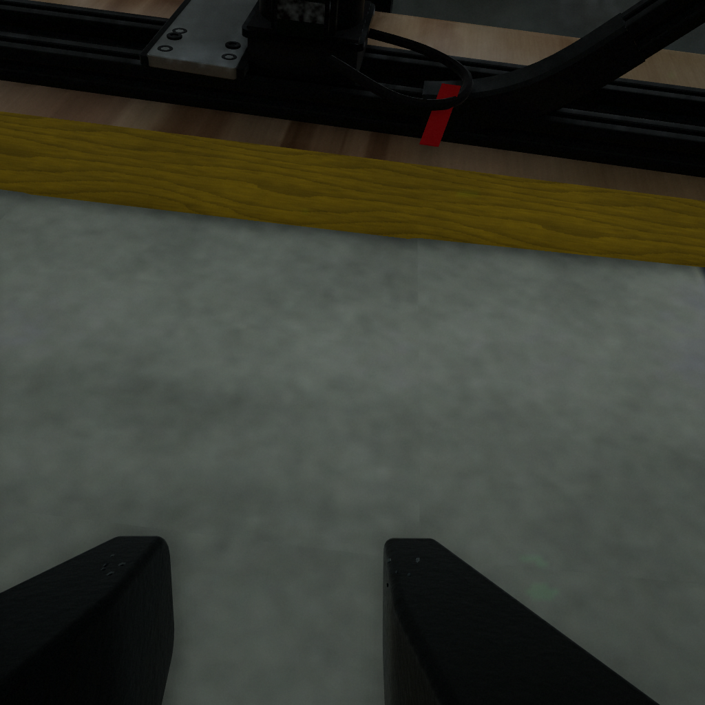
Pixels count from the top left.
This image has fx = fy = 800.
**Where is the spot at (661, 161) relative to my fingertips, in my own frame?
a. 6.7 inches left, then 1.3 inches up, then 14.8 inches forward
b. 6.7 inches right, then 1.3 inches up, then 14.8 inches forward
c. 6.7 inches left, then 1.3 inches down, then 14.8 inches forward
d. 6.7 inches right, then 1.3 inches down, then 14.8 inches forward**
b

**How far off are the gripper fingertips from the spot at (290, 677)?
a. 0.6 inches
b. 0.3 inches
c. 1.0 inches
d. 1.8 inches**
c

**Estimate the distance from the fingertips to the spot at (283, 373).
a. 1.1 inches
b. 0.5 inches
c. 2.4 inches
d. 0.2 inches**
c

